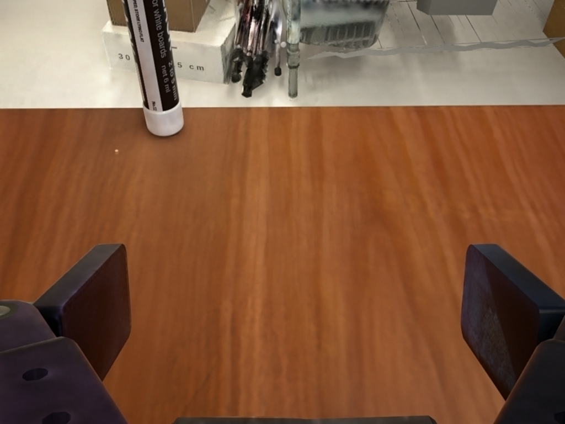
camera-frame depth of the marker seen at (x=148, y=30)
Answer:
Around 24.1 cm
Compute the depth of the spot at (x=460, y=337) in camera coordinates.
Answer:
Around 21.3 cm
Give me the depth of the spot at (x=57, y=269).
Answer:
Around 23.1 cm
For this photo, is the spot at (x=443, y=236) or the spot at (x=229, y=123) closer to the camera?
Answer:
The spot at (x=443, y=236)
